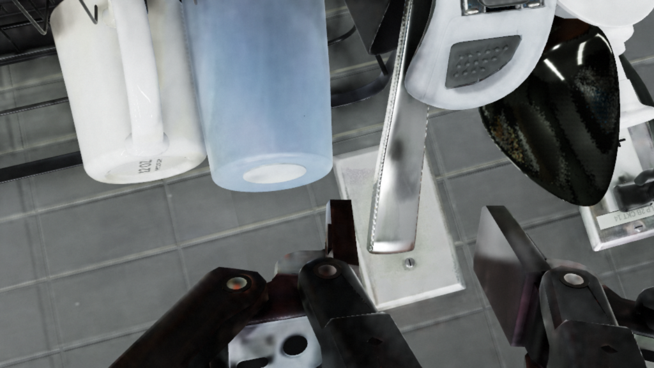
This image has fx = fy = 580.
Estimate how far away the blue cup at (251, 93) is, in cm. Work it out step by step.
Actual size ≈ 7.8 cm
Endpoints: (196, 97), (330, 88)
Size in the image = sqrt((330 - 196)^2 + (97 - 88)^2) = 134 px
Distance = focal length * actual size / size in the image = 580 * 7.8 / 134 = 33.8 cm
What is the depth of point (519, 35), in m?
0.16
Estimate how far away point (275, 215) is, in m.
0.41
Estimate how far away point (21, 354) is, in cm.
39.3
